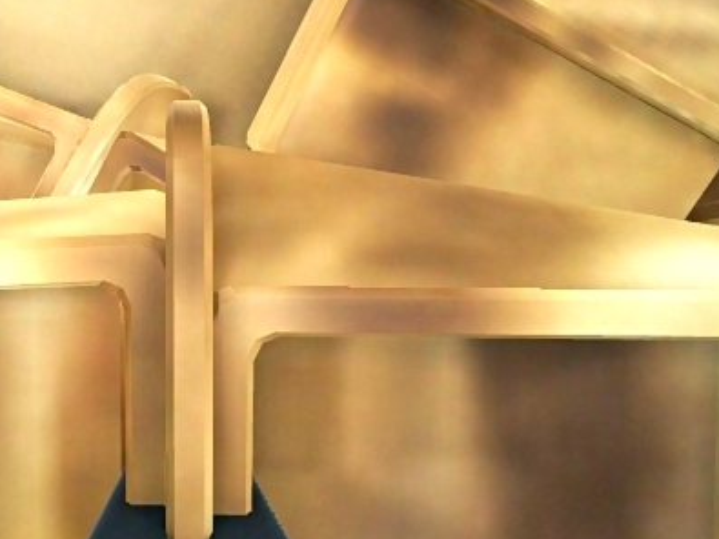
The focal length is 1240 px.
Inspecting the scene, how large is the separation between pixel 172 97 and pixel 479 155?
43 mm

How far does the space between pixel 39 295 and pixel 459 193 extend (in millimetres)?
40

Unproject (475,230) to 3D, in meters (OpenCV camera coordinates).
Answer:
(0.009, -0.003, 0.102)

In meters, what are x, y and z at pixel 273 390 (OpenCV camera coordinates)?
(-0.008, 0.012, 0.119)

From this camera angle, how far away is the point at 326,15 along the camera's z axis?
0.537 ft

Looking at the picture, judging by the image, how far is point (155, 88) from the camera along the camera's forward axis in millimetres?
162

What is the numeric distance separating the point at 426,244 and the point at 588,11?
75mm

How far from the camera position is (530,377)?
0.116 metres

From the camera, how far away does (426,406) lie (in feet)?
0.386

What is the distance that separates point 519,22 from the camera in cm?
15.7

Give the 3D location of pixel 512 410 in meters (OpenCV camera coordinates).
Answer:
(0.014, 0.013, 0.117)

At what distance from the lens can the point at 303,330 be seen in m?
0.091

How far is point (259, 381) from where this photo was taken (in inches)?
4.69

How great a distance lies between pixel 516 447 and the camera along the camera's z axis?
0.385 ft

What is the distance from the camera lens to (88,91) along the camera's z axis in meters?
0.187
